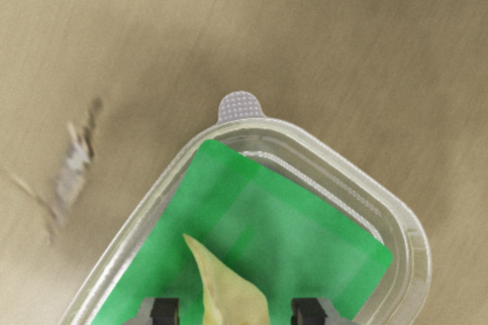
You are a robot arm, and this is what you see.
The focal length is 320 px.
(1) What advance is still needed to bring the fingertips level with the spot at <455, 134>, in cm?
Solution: 1.0 cm.
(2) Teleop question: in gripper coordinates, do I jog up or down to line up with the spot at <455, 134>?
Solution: Up.
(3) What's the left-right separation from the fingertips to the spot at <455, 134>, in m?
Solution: 0.097 m to the right.
